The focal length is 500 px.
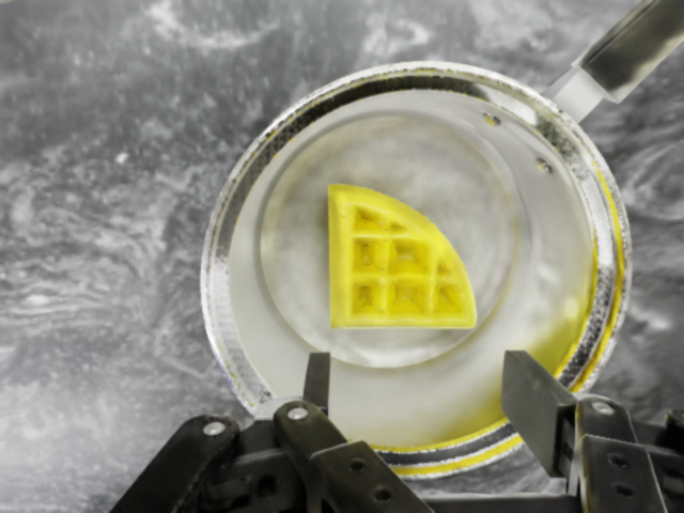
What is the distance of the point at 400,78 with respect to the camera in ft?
0.635

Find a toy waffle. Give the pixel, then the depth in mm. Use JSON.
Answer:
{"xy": [371, 243], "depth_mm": 264}

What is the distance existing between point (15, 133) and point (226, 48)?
126mm

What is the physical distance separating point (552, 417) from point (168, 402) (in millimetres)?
252

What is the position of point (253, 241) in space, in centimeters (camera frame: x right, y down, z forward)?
(-4.9, -0.9, 28.1)

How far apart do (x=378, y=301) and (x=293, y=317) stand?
0.198ft

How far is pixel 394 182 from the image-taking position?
0.291m

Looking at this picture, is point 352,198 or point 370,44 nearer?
point 352,198

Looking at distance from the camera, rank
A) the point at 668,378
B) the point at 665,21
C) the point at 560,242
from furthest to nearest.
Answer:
the point at 668,378 > the point at 560,242 > the point at 665,21

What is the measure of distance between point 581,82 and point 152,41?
0.710ft

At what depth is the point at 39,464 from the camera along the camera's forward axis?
0.320m

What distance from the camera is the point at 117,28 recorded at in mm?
269

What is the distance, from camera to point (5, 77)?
271 mm

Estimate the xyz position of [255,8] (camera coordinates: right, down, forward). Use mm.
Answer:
(-47, -134, 271)

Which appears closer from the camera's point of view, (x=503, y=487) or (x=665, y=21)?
(x=665, y=21)

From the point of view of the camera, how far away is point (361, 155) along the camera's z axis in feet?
0.940

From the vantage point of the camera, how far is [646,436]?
11.7 cm

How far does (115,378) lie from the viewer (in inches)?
12.22
